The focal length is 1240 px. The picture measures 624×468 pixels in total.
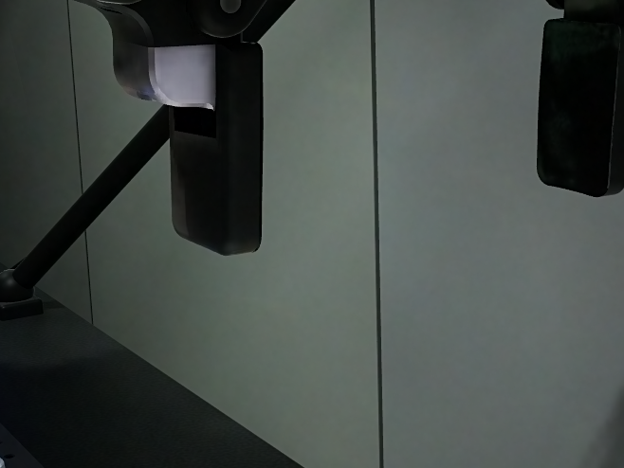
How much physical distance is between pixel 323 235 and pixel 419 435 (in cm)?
36.5

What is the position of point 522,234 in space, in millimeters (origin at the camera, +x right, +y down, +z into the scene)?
(270, 1, 1597)

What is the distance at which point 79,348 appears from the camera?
101.8 cm

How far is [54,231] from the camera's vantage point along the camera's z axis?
3.563 feet

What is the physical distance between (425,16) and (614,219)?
1.390 ft

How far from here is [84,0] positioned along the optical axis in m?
0.20

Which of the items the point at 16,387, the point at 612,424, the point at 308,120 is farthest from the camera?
the point at 308,120

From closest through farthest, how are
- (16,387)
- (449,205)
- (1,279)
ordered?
1. (16,387)
2. (1,279)
3. (449,205)

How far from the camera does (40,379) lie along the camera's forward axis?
947 mm

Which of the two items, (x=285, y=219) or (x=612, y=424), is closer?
(x=612, y=424)

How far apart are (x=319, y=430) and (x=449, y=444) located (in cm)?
37.6

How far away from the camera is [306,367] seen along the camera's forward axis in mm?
2129

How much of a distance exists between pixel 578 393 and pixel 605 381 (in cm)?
5.5

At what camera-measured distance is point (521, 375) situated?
1641 millimetres

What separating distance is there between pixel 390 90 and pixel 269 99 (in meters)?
0.35

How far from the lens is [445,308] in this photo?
5.781ft

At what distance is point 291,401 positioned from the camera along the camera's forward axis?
7.199 ft

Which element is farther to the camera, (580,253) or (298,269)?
(298,269)

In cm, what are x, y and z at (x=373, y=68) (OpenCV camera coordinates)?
(9.0, -24.4, 182.9)

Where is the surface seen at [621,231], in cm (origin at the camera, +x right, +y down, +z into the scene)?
(36.0, -0.3, 144.6)

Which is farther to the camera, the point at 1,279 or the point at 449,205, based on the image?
the point at 449,205

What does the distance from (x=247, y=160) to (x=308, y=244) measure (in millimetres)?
1849

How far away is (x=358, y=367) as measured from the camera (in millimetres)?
1984
